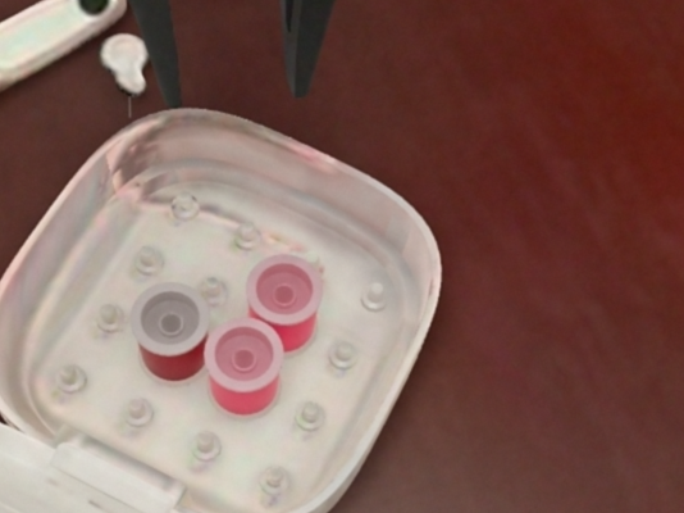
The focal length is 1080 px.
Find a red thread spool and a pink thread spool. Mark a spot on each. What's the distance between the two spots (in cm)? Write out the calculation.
Red thread spool: at (176, 353), depth ≈ 30.7 cm
Pink thread spool: at (296, 302), depth ≈ 32.3 cm
Difference in the image plane ≈ 3.6 cm
Depth difference = 32.3 − 30.7 = 1.6 cm
Straight-line distance = √(difference in the image plane² + depth difference²) = √(3.6² + 1.6²) = 3.9 cm
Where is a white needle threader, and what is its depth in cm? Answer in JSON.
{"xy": [124, 64], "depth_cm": 37.6}
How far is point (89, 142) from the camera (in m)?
0.36
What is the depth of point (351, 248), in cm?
35.7
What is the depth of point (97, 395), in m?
0.33
